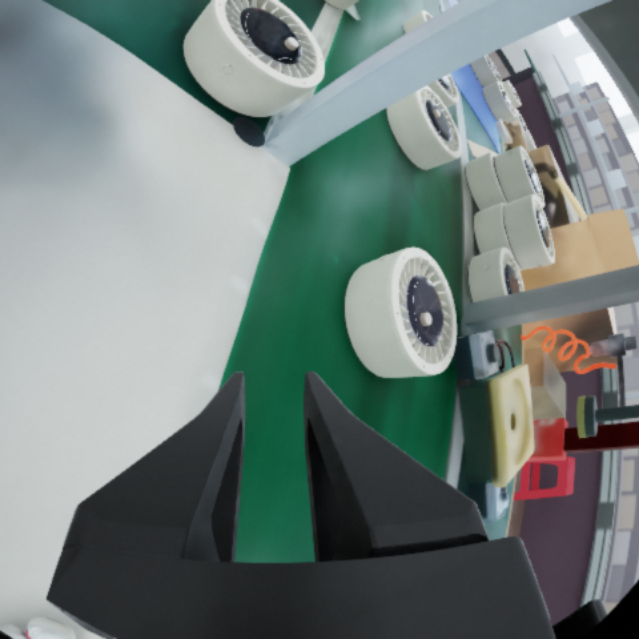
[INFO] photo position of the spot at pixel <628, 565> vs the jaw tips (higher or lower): lower
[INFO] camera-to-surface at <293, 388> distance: 371 mm
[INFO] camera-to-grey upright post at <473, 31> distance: 219 mm
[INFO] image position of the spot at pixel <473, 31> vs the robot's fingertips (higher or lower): higher
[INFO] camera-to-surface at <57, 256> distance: 251 mm
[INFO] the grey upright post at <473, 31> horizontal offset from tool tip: right 145 mm
